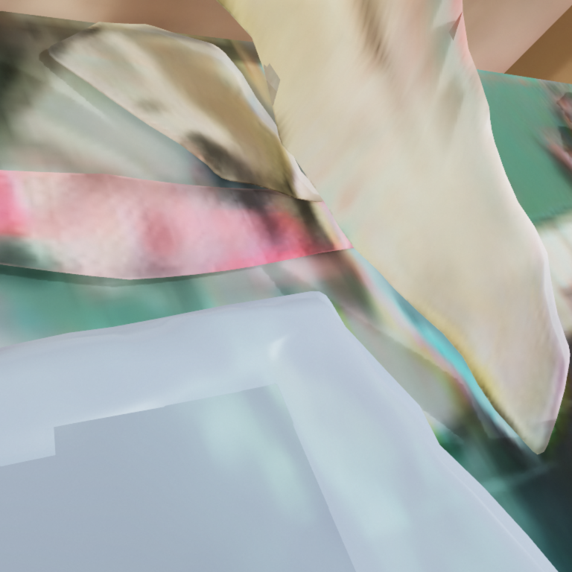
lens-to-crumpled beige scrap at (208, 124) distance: 19.5 cm
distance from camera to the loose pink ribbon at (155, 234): 16.0 cm
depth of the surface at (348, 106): 16.8 cm
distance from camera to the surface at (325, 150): 17.3 cm
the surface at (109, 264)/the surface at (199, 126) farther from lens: The surface at (199, 126)
